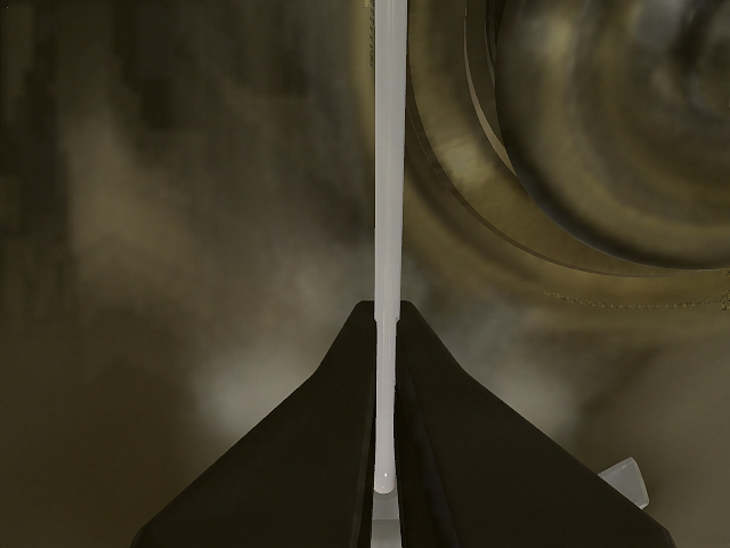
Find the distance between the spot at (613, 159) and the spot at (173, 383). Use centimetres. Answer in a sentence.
The actual distance between the spot at (613, 159) and the spot at (173, 383) is close to 9.7 centimetres.
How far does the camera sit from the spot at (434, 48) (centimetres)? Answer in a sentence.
The spot at (434, 48) appears at a camera distance of 13.4 centimetres.
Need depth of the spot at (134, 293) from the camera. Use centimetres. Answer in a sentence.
Judging by eye, the spot at (134, 293) is 15.2 centimetres from the camera.
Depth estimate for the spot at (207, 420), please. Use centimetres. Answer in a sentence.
The spot at (207, 420) sits 17.7 centimetres from the camera.
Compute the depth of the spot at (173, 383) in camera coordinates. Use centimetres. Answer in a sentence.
The spot at (173, 383) has a depth from the camera of 16.8 centimetres.
